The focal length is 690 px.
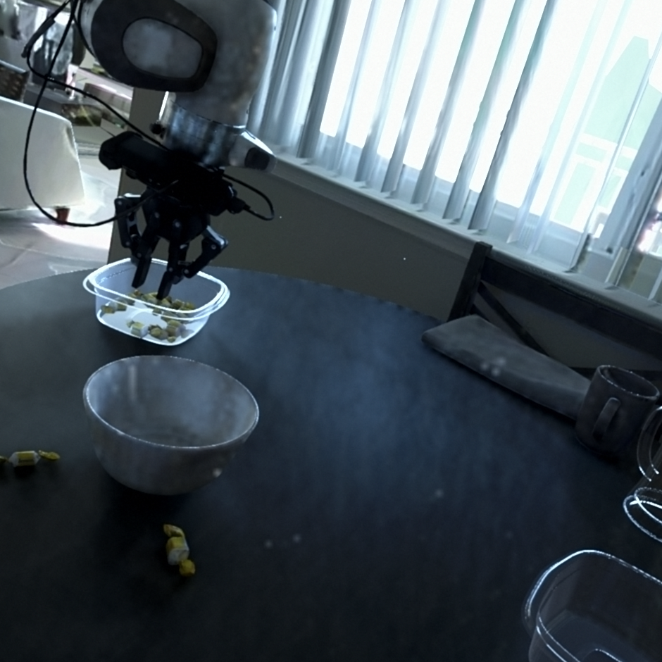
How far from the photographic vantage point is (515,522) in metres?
0.762

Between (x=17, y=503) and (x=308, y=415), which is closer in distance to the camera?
(x=17, y=503)

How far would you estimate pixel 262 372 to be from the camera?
91.7cm

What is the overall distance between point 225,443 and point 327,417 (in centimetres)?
26.7

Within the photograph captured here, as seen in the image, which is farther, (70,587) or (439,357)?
(439,357)

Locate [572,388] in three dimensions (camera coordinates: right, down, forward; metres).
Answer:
(0.382, 0.091, 1.086)

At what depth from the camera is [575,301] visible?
1303mm

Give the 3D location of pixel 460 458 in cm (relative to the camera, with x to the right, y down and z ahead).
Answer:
(16.1, 15.9, 85.5)

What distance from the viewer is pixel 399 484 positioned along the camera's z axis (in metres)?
0.768

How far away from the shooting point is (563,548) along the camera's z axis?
0.742 m

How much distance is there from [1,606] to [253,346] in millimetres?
531

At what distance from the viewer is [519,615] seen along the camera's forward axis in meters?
0.630

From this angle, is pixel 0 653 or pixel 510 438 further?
pixel 510 438

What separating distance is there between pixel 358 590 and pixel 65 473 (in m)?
0.285

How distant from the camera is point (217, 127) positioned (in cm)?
70.3

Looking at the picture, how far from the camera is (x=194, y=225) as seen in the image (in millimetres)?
775

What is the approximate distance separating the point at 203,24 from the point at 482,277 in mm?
838
